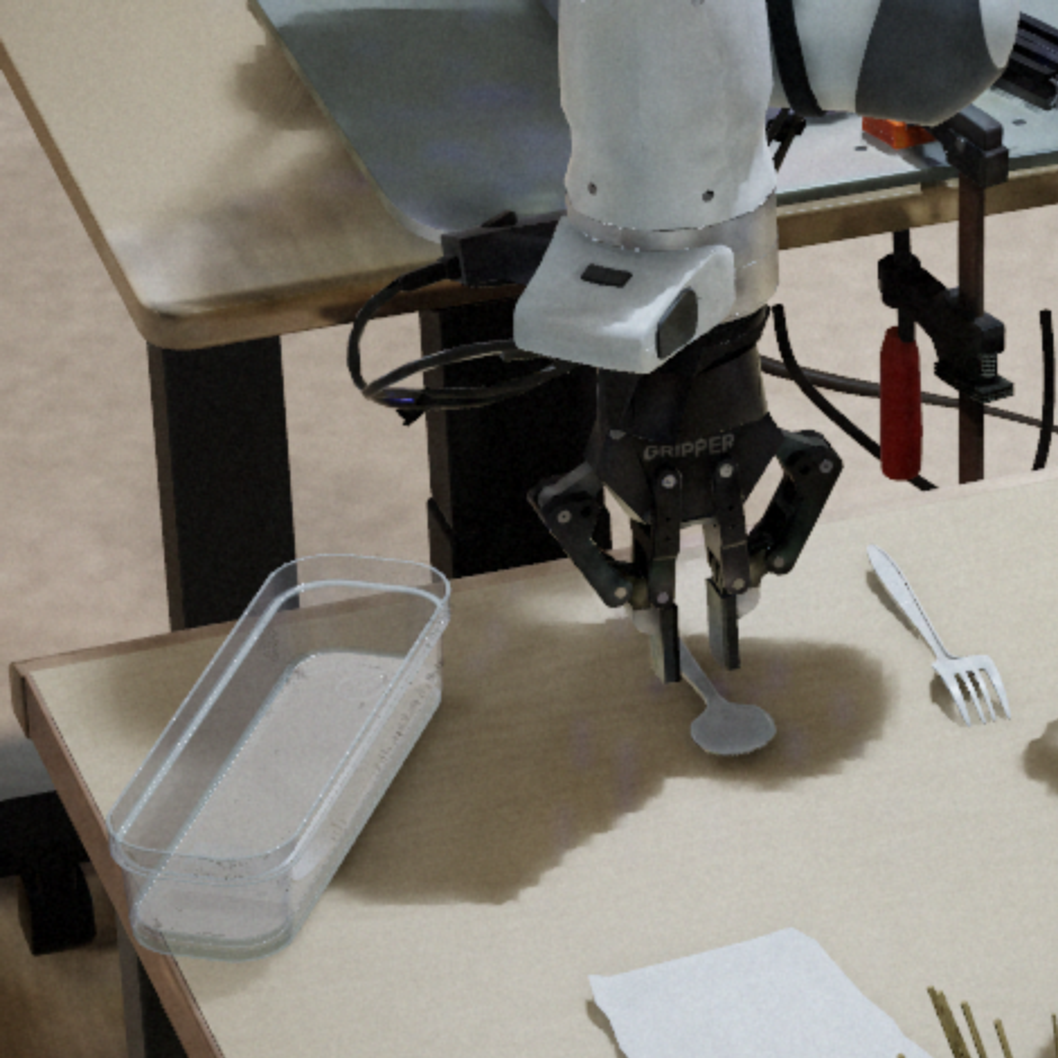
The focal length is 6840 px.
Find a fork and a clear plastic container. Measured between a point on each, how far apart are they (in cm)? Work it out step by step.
Fork: at (946, 660), depth ≈ 296.6 cm
Clear plastic container: at (201, 800), depth ≈ 286.2 cm
Offset across the image ≈ 31.8 cm
Depth offset = 296.6 - 286.2 = 10.4 cm
Total distance = √(offset across the image² + depth offset²) = √(31.8² + 10.4²) = 33.5 cm
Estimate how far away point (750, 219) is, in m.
2.81
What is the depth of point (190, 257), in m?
3.23
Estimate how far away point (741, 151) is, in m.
2.79
